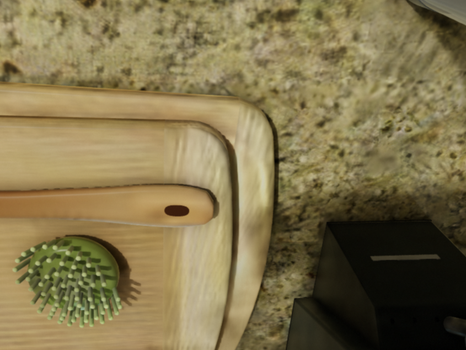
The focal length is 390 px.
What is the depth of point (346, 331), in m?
0.300
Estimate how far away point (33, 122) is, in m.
0.265
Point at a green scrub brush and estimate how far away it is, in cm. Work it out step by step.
Pixel: (83, 274)
Opposite edges: (29, 286), (119, 278)
Apparent size = √((119 − 29)² + (286 − 278)²) = 90 px
True size ≈ 6.4 cm
Distance = focal length × true size ÷ apparent size = 390 × 6.4 ÷ 90 = 27.7 cm
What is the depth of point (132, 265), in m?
0.323
